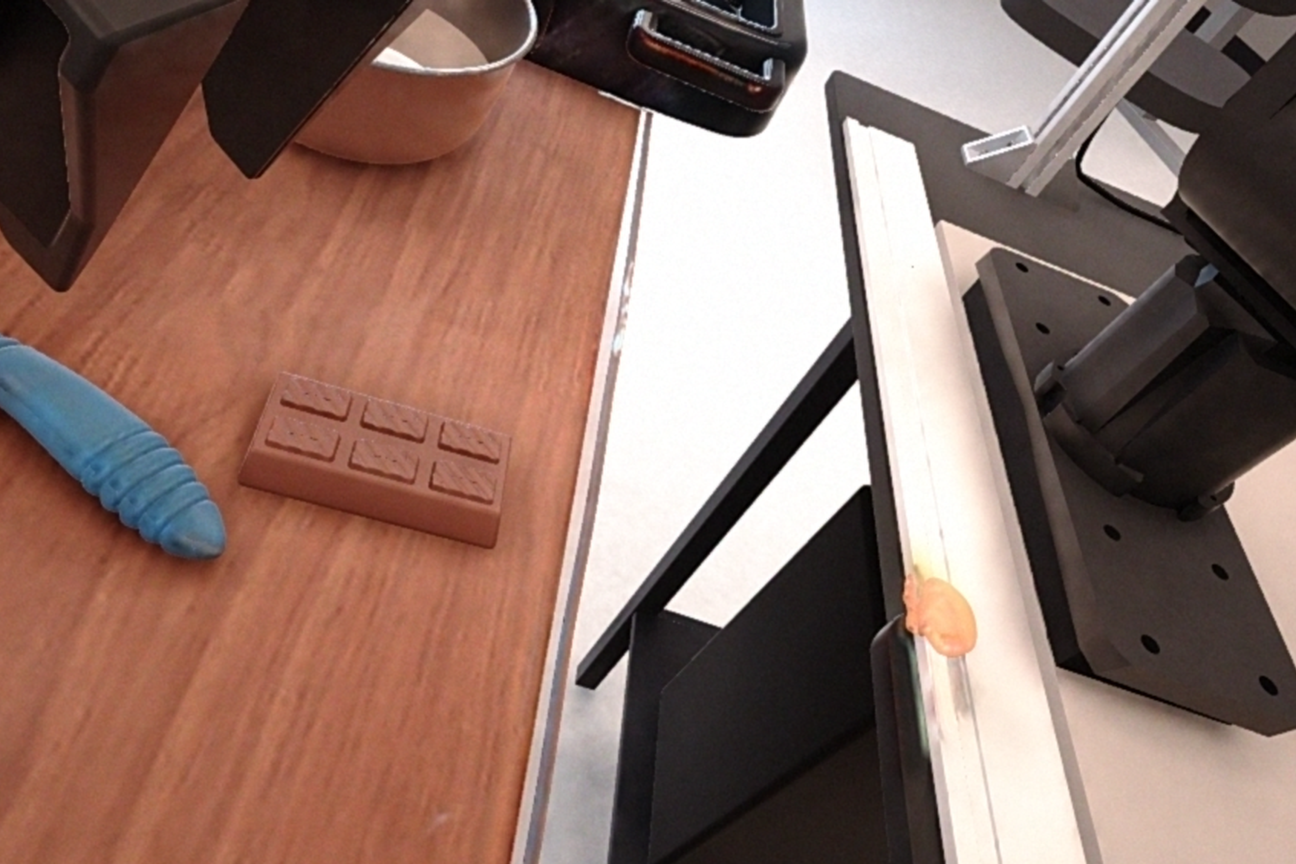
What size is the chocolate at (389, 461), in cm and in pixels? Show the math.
Real span ≈ 6.4 cm
Edges: (257, 427), (504, 491)
Apparent span = √((504 − 257)² + (491 − 427)²) = 255 px
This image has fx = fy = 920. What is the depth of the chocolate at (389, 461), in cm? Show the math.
Distance = focal length × real span / apparent span = 920 × 6.4 / 255 = 23.1 cm
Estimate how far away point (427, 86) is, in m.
0.293
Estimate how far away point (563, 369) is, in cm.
29.1
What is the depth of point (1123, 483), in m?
0.295
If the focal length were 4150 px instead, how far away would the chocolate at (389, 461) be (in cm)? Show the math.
Distance = focal length × real span / apparent span = 4150 × 6.4 / 255 = 104.2 cm
